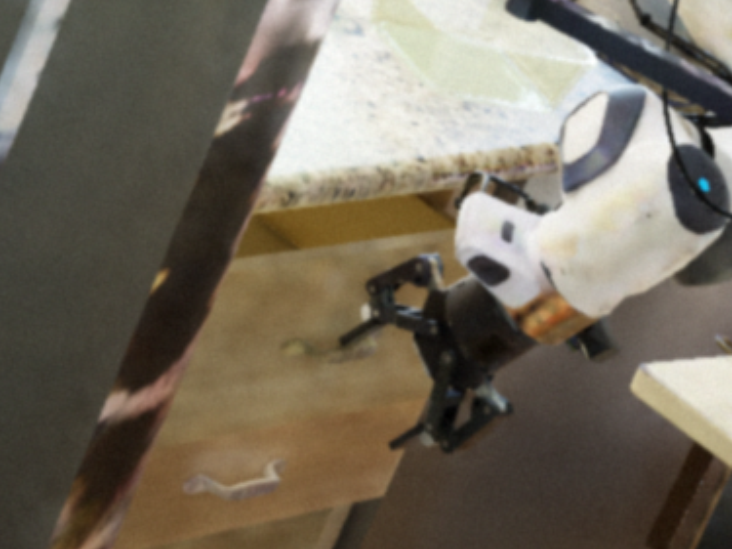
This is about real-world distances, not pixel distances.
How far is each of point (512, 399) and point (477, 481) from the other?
3.49 inches

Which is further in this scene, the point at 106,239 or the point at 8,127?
the point at 106,239

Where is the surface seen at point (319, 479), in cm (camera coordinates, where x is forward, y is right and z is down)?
(372.7, -3.9, 16.9)

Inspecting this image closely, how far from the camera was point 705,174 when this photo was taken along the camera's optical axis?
3.350 m

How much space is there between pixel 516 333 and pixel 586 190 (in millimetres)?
124

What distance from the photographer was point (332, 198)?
11.526ft

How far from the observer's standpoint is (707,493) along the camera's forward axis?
4.400 m

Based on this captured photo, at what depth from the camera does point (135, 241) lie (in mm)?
3061

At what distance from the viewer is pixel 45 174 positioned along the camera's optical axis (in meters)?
2.947

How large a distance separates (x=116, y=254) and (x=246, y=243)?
74.1 cm

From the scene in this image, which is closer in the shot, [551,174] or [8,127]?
[8,127]

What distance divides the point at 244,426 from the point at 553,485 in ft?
2.247

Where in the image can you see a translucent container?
[467,24]

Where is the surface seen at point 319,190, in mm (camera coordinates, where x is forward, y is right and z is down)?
(3492, -36, -65)

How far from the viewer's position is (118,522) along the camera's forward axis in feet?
10.758

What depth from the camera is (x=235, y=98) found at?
3.072m

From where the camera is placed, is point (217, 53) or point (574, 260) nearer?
point (217, 53)

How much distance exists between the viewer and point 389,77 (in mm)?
3736
